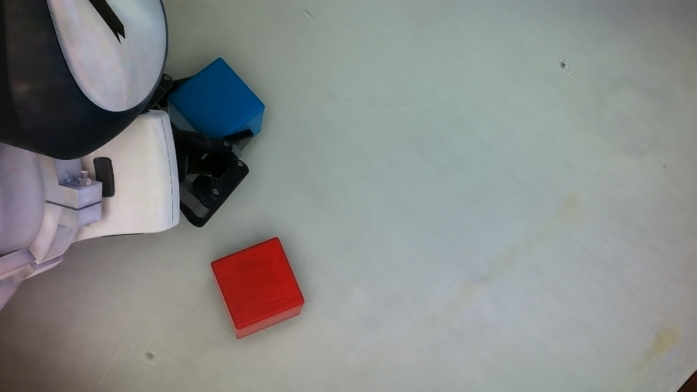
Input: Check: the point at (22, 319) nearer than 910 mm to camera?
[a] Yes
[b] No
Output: a
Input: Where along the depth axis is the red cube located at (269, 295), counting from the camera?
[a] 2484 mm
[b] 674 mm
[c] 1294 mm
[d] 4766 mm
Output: b
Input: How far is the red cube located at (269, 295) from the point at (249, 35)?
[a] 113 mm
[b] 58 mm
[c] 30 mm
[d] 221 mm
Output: d
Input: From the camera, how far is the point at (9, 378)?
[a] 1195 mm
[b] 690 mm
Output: b
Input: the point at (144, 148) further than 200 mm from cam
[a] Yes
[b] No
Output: a
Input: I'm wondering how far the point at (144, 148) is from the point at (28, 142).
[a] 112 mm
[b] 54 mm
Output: a
